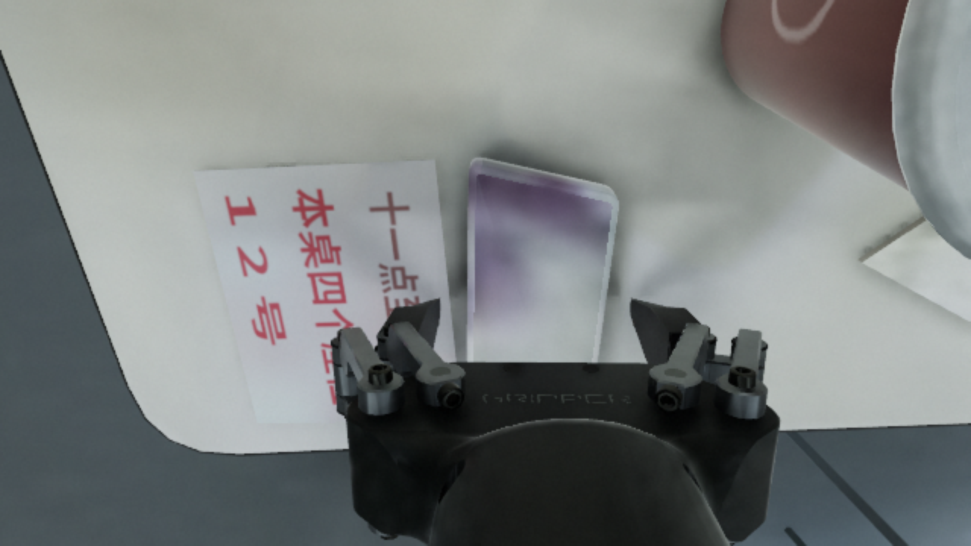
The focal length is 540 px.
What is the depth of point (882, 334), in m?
0.23
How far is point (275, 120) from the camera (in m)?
0.21
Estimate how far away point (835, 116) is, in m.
0.12
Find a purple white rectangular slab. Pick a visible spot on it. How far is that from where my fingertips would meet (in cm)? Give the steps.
Where the fingertips would meet: pixel (533, 299), depth ≈ 23.2 cm
Purple white rectangular slab: pixel (533, 316), depth ≈ 21.9 cm
Ahead = object depth - fingertip depth = 21.9 - 23.2 = -1.3 cm
Right of the fingertips ≈ -0.1 cm
Down from the fingertips ≈ 0.6 cm
Distance = √(ahead² + right² + down²) = √((-1.3)² + (-0.1)² + 0.6²) = 1.4 cm
